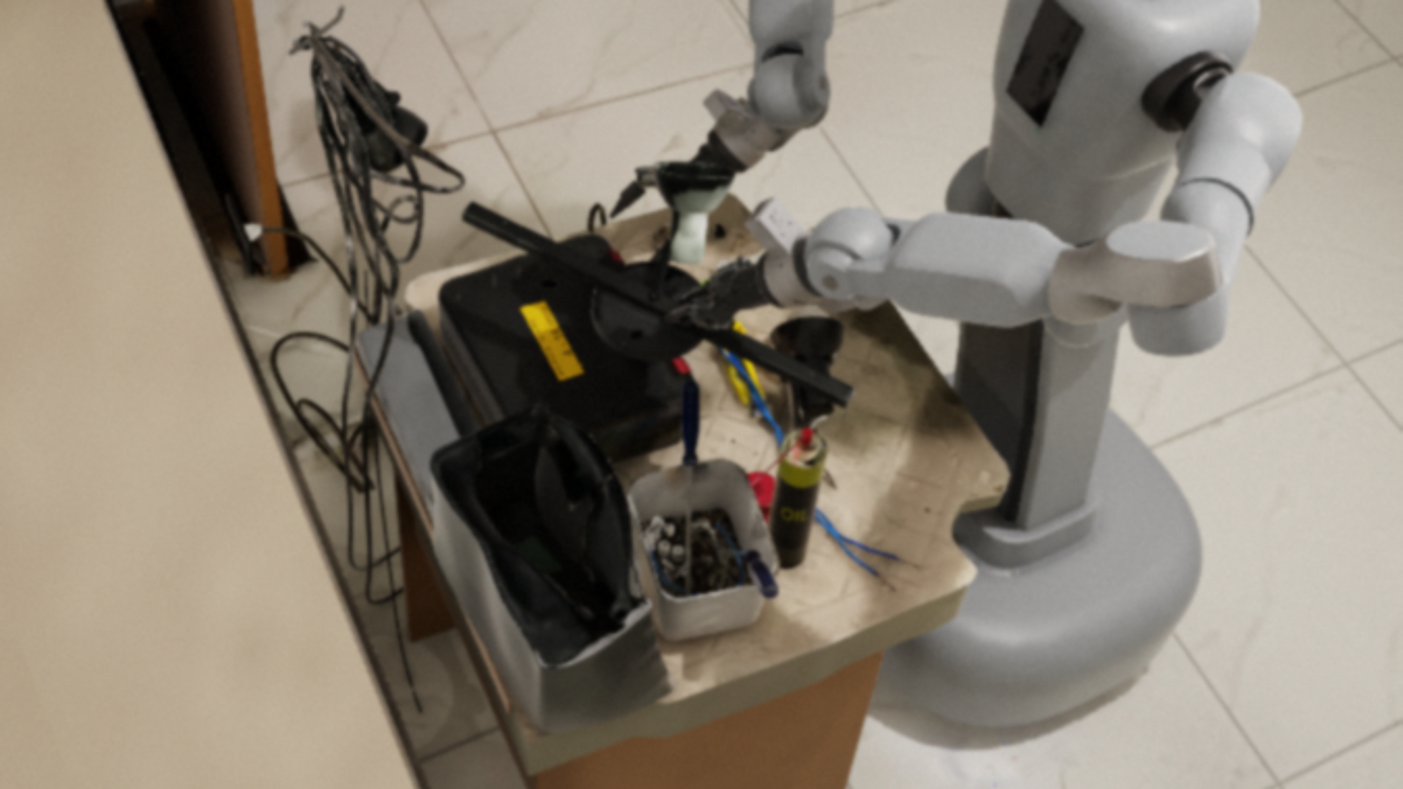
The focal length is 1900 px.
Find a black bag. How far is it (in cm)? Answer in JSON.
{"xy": [534, 474], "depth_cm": 232.8}
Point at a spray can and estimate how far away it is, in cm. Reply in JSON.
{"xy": [810, 445], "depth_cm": 215.5}
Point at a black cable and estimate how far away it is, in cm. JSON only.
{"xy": [393, 262], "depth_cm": 217.3}
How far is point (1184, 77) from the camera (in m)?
2.063
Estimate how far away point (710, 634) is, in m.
2.247
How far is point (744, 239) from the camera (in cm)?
265.7
